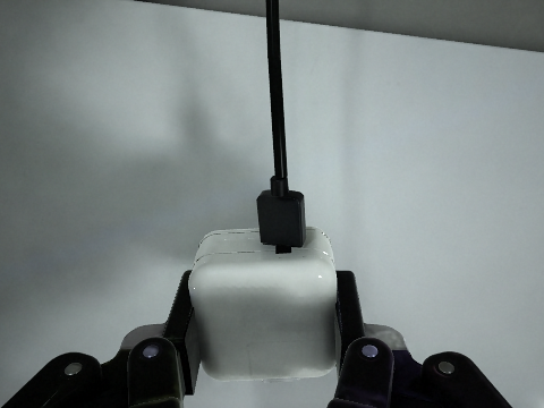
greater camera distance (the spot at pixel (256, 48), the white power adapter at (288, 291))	The spot at pixel (256, 48).
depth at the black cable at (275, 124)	14.7 centimetres.
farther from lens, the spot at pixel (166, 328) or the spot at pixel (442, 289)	The spot at pixel (442, 289).
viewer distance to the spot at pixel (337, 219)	23.3 centimetres.
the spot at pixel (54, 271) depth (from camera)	24.2 centimetres.
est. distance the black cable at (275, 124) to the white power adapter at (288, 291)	4.9 centimetres.
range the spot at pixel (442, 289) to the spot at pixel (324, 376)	6.6 centimetres.
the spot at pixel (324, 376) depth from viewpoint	23.2 centimetres.
